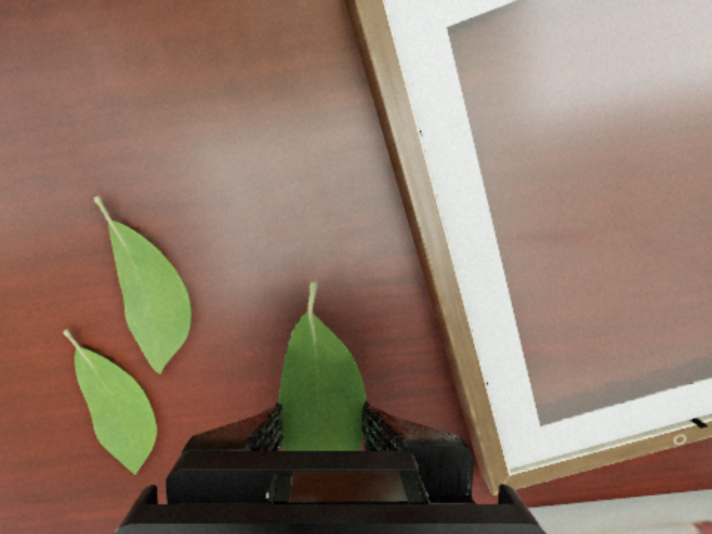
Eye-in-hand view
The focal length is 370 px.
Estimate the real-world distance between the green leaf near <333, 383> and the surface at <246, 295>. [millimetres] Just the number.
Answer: 82
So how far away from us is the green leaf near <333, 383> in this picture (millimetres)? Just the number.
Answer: 184
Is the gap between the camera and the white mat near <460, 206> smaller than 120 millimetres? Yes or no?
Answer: No.
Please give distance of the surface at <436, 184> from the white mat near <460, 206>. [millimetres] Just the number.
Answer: 18
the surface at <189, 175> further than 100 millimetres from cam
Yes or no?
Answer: Yes.
